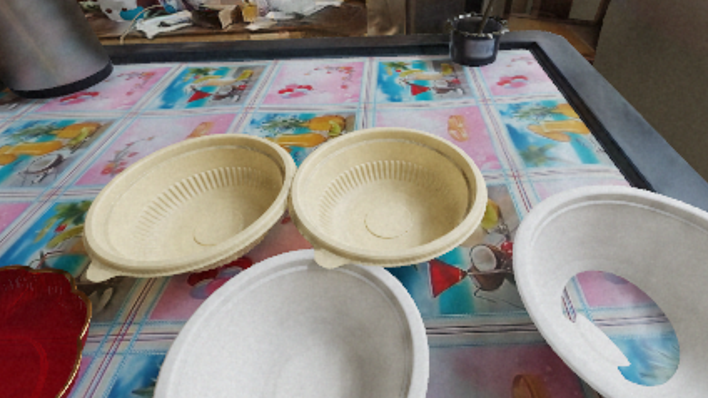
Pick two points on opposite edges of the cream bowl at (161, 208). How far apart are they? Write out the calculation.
Real size ≈ 14.3 cm
Edges: (85, 216), (288, 194)
Size in the image = √((288 - 85)² + (216 - 194)²) = 204 px
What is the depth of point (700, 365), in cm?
20.6
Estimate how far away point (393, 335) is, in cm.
20.2
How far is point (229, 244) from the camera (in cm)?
22.7
